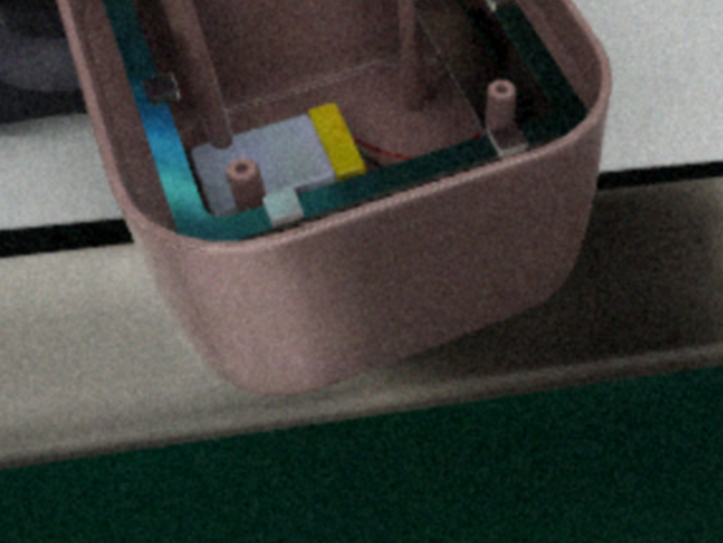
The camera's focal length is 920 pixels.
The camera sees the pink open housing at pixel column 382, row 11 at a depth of 218 mm.
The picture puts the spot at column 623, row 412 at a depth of 183 mm.
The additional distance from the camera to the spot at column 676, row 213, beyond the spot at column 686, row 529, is 32 mm.
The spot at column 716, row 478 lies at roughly 174 mm from the camera.
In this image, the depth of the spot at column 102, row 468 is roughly 189 mm.
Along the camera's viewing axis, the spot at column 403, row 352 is 179 mm out.
